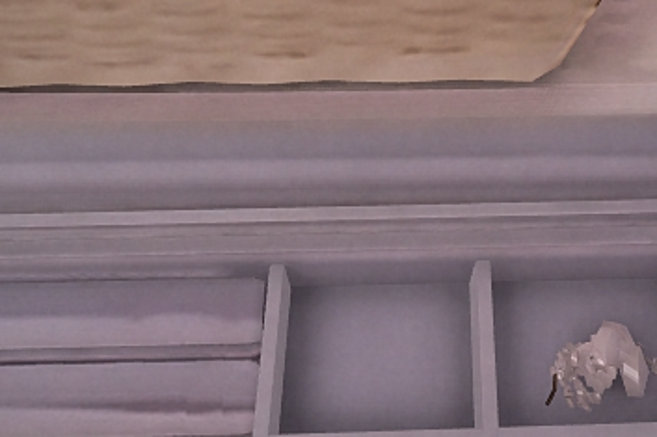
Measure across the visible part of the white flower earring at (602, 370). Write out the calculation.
Real size ≈ 2.4 cm
Opposite edges: (568, 407), (632, 339)
Size in the image = √((632 − 568)² + (407 − 339)²) = 93 px
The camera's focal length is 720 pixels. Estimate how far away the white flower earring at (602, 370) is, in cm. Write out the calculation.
Distance from the camera = focal length × real size / size in the image = 720 × 2.4 / 93 = 18.6 cm
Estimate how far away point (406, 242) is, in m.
0.183
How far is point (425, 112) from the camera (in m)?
0.174
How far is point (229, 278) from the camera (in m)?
0.196
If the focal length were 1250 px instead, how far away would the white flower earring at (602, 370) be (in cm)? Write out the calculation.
Distance from the camera = focal length × real size / size in the image = 1250 × 2.4 / 93 = 32.3 cm
